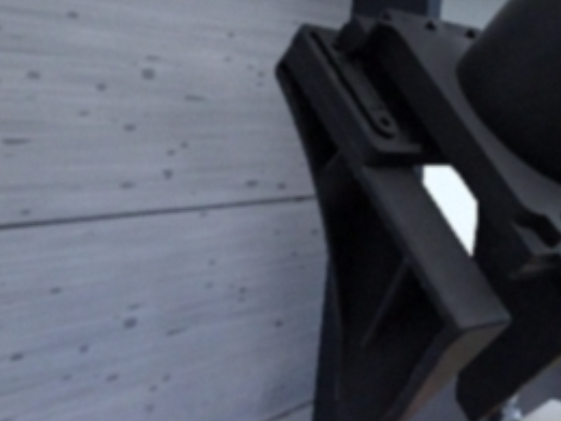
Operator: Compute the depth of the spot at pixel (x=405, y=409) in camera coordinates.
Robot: Approx. 230 millimetres
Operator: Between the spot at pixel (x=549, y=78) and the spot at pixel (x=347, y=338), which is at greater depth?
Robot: The spot at pixel (x=347, y=338)
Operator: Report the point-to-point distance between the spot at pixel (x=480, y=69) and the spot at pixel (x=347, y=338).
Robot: Approx. 89 millimetres
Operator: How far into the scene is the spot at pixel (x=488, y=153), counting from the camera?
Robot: Approx. 210 millimetres
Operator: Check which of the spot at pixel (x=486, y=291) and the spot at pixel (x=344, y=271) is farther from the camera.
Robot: The spot at pixel (x=344, y=271)
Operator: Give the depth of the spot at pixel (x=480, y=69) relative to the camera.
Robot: Approx. 222 millimetres
